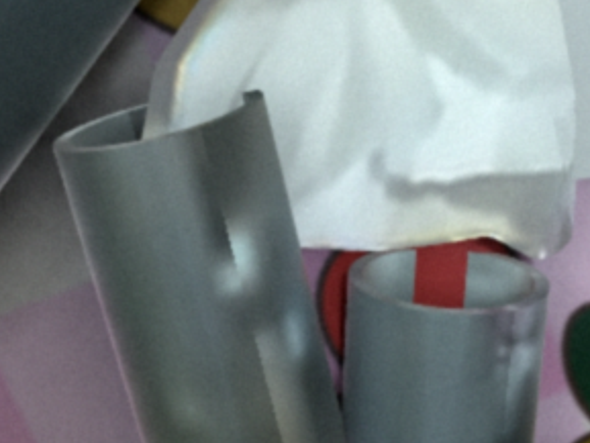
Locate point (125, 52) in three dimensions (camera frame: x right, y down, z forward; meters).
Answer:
(-0.022, -0.022, 0.154)

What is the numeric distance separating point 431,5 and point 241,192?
0.110 feet

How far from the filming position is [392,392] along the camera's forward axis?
0.14 metres

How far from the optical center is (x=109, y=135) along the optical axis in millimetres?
152

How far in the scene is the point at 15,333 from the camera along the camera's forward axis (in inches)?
6.55

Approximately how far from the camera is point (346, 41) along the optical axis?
5.67 inches

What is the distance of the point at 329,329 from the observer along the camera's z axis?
0.16 m

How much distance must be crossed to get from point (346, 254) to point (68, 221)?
0.04m

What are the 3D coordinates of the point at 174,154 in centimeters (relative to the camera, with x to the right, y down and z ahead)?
(-1.3, -0.7, 13.1)

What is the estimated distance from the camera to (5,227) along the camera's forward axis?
0.16 m

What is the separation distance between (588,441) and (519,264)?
32 mm

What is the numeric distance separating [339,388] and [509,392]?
3.1 centimetres

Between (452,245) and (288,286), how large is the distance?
2.9 centimetres

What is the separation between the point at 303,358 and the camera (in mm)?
144

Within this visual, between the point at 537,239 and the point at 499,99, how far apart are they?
0.75 inches

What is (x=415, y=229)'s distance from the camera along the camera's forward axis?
0.15m

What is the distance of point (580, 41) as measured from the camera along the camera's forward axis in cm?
14.9

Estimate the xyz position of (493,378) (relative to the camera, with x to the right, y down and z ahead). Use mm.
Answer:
(24, 19, 141)
